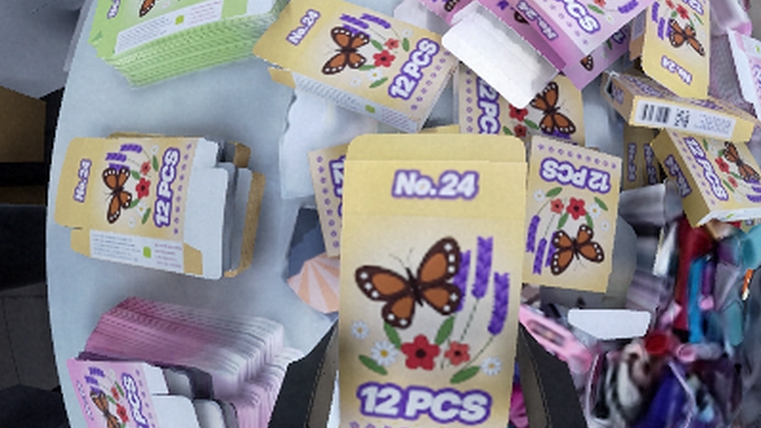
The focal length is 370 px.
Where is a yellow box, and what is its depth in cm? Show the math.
Position in the image: (431, 331)
Endpoints: (338, 288), (519, 295)
Apparent span = sqrt((519 - 338)^2 + (295 - 288)^2) = 181 px
True span ≈ 6.5 cm
Depth = focal length * true span / apparent span = 370 * 6.5 / 181 = 13.3 cm
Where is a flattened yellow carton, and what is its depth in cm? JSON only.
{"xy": [109, 197], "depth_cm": 18.5}
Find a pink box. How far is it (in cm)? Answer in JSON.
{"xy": [517, 60], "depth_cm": 20.3}
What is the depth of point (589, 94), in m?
0.250
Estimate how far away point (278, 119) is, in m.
0.228
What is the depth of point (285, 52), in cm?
19.6
